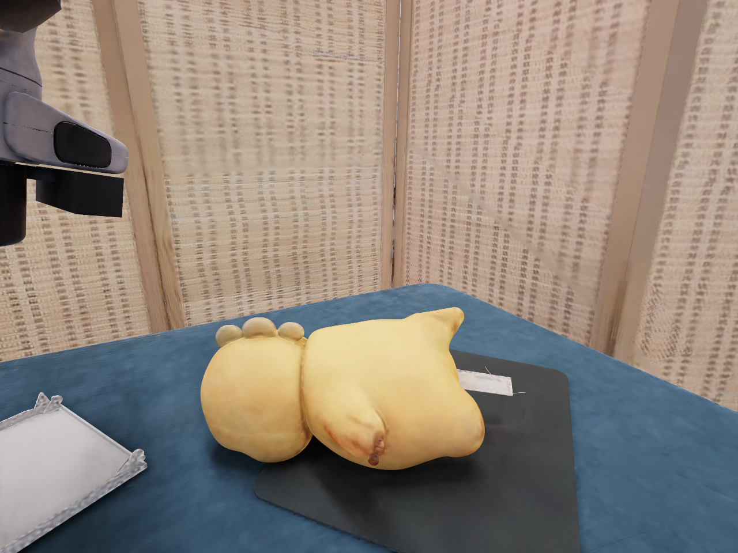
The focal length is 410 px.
* **the yellow plush toy located at x=396, y=386 depth estimate:** 269 mm
* **real distance the yellow plush toy located at x=396, y=386 to pixel x=369, y=51:** 775 mm
* **camera range to pixel x=118, y=146:** 268 mm
* **pixel x=737, y=52 observed depth:** 511 mm
* **nearer the camera, pixel x=215, y=499 or pixel x=369, y=51:** pixel x=215, y=499
* **spatial distance pixel x=448, y=181 to pixel x=737, y=52:** 441 mm
